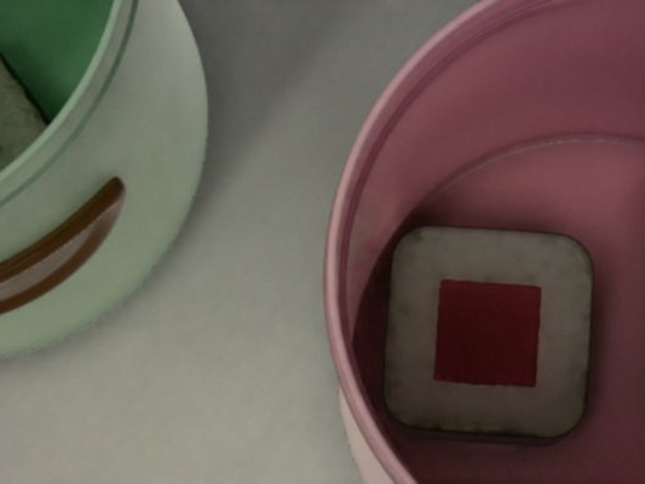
Okay, the point at (505, 220) versus the point at (91, 94): which one's closer to the camera? Answer: The point at (91, 94) is nearer the lens.
Camera distance of the point at (269, 357)? Answer: Roughly 58.0 cm.
What is the direct line distance between the point at (478, 372) and the point at (115, 389)? Answer: About 8.5 cm apart.
In this picture, how far from the camera is the point at (115, 389)? Answer: 58.0 cm, roughly.
